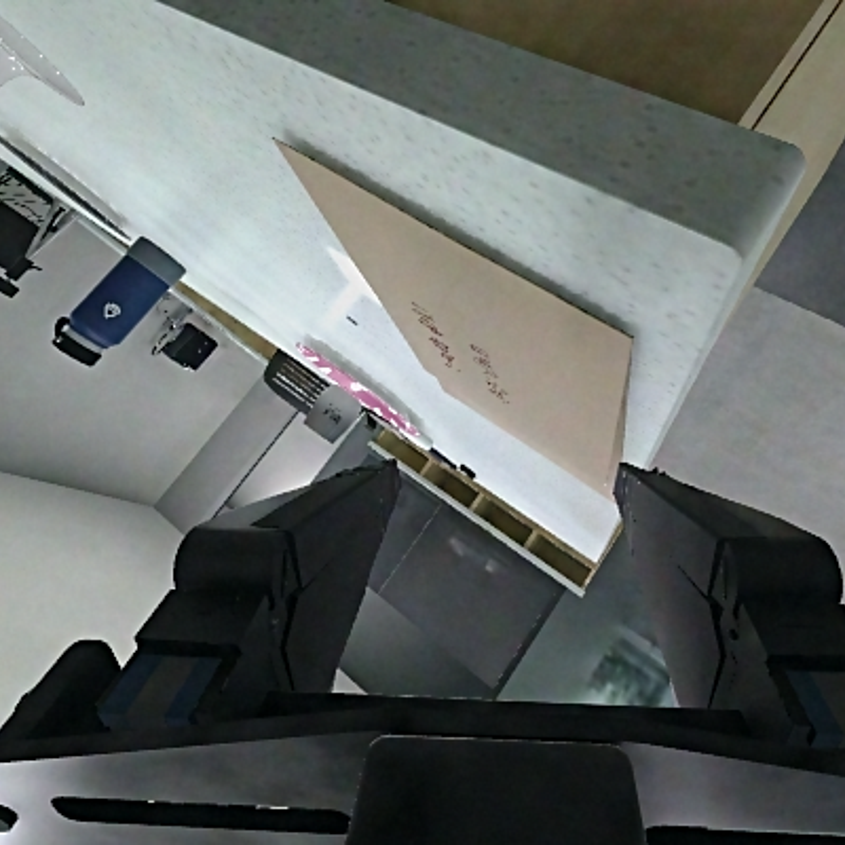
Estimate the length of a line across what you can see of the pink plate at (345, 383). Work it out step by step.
True size ≈ 19.1 cm
Edges: (302, 344), (415, 429)
Apparent size = √((415 - 302)² + (429 - 344)²) = 141 px
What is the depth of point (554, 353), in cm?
22.3
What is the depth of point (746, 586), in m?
0.089
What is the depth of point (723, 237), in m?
0.121
